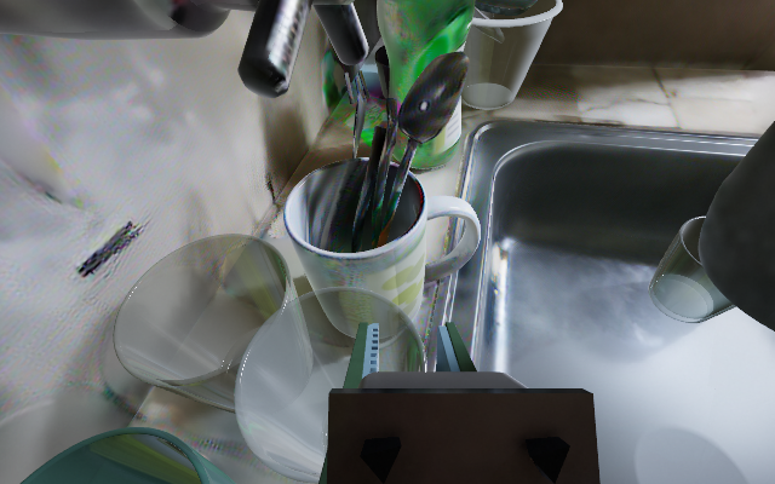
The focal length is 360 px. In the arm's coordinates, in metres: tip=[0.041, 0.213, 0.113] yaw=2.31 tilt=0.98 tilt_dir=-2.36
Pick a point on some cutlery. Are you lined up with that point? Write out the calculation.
Cutlery: pixel (422, 122)
Going straight down, the gripper lands at: (410, 396)
Offset right in the picture ≈ 0.014 m
Offset up in the picture ≈ 0.119 m
Picture right, in the arm's axes = (cos(yaw), sin(yaw)) = (cos(2.31), sin(2.31)) = (-0.674, 0.739)
Picture up, in the arm's axes = (-sin(yaw), cos(yaw)) = (-0.739, -0.674)
Move = offset right × picture right + offset up × picture up = 0.014 × (-0.674, 0.739) + 0.119 × (-0.739, -0.674) = (-0.097, -0.070) m
Goal = tip + move = (0.041, 0.213) + (-0.097, -0.070) = (-0.056, 0.143) m
Length of the move = √((-0.097)² + (-0.070)²) = 0.120 m
Lined up (within 0.02 m)? 0.120 ≥ 0.02, so no
